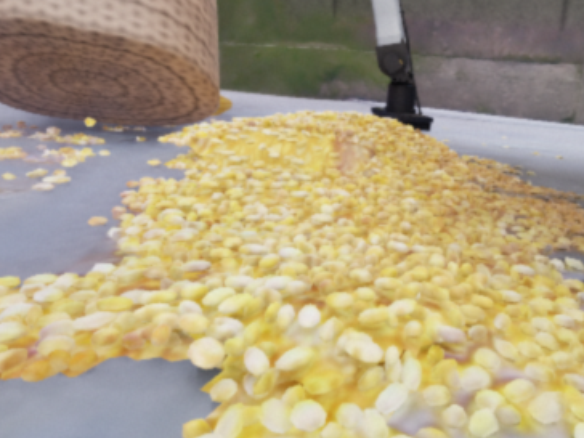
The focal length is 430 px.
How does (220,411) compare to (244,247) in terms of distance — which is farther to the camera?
(244,247)

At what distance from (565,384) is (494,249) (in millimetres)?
109

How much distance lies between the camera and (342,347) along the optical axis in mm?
151

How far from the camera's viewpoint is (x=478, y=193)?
323mm

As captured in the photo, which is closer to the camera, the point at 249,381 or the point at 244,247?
the point at 249,381

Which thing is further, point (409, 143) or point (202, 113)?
point (202, 113)

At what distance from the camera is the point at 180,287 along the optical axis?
0.639 ft

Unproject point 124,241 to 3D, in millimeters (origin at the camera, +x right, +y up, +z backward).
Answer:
(-81, -9, -259)

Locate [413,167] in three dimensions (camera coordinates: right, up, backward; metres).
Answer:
(0.103, 0.043, -0.343)

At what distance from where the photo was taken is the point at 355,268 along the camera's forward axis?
0.623 feet

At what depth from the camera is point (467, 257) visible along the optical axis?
20.7cm

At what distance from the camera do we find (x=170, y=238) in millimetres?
249

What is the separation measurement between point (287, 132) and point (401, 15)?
609mm

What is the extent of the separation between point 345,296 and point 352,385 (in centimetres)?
3.3

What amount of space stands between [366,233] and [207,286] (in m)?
0.09

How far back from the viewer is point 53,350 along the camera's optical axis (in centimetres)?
16.9

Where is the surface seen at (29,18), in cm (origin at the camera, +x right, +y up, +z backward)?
(-21.4, 17.7, -42.6)

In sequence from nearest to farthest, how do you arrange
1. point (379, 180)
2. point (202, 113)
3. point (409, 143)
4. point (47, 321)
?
point (47, 321), point (379, 180), point (409, 143), point (202, 113)

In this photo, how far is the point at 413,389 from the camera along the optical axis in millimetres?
139

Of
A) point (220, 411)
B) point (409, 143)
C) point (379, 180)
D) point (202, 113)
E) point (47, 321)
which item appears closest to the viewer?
point (220, 411)

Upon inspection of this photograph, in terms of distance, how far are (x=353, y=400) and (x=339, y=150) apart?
23.2cm

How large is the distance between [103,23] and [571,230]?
444 mm

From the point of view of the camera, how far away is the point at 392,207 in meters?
0.26
